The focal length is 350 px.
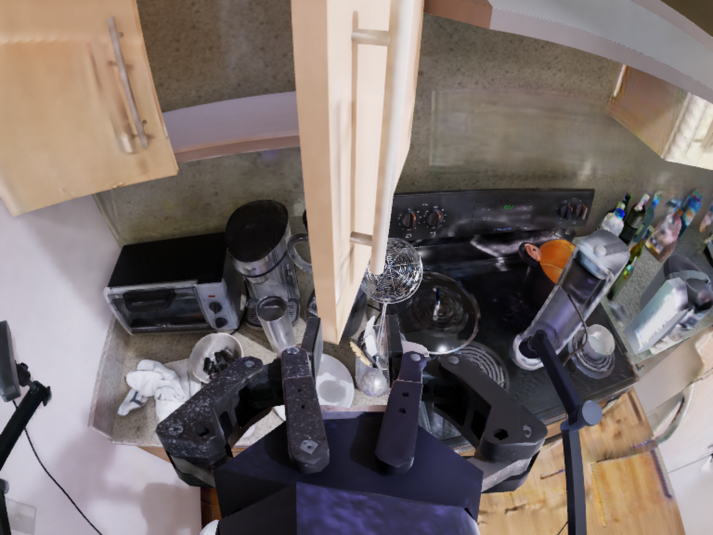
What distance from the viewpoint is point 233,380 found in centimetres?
12.8

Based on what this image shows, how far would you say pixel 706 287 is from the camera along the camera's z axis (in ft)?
2.631

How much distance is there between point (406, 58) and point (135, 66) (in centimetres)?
45.7

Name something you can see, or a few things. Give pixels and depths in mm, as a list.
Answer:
- white bowl (202, 345): 896 mm
- toaster oven (142, 262): 898 mm
- cabinet door (346, 216): 245 mm
- wire strainer (377, 358): 827 mm
- coffee maker (265, 232): 822 mm

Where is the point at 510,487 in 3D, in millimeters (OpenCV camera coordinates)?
(56, 80, 100)

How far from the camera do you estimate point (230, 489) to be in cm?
8.2

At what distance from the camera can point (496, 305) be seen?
1.020m

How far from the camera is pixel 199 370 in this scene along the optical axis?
2.834 feet

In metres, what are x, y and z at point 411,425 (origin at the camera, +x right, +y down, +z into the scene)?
(0.018, 0.050, 0.101)

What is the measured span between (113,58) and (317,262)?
1.528 feet

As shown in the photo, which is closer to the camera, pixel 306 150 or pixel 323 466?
pixel 323 466

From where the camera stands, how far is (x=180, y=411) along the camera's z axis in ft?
0.350

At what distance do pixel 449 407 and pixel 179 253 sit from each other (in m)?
0.966

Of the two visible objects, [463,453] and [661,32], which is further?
[463,453]

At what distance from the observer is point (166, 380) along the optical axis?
2.728ft

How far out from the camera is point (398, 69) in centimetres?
16.3

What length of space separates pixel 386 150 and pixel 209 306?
2.701 ft

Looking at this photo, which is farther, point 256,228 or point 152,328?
point 152,328
